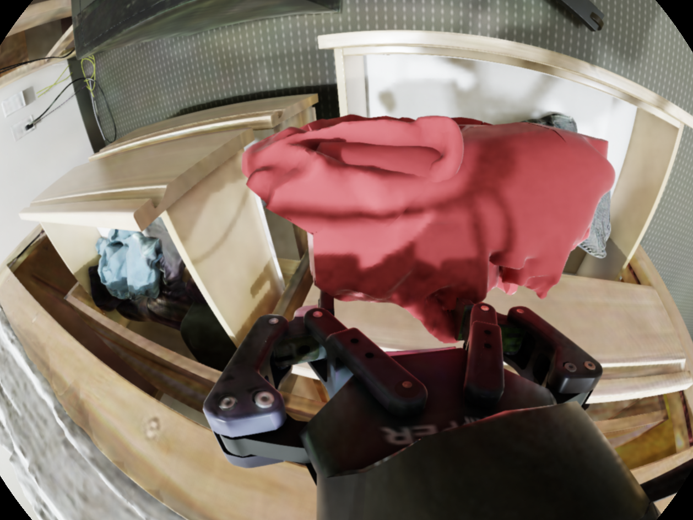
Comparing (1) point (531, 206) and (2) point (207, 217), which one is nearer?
(1) point (531, 206)

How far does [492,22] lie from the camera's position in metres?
0.480

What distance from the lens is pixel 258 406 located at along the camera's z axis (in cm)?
6.6

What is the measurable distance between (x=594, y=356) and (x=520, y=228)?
282mm

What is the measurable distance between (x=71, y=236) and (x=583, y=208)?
915 mm

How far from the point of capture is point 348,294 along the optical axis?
14.7 centimetres

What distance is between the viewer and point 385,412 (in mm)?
68

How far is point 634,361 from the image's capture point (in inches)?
8.25

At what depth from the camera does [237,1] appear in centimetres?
32.5

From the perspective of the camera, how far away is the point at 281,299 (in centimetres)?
45.9

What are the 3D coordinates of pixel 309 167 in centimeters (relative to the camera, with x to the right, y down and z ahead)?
(-1.4, -3.4, 9.8)

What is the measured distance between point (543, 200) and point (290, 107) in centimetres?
40.8

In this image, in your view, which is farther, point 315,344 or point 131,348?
point 131,348

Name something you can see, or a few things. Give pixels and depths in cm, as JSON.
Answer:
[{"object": "drawer", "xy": [231, 214], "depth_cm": 32.3}]

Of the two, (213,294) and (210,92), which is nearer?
(213,294)

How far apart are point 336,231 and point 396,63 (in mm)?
454

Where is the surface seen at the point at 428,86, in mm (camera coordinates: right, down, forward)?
(147, -309, 417)

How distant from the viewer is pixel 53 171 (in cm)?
77.8
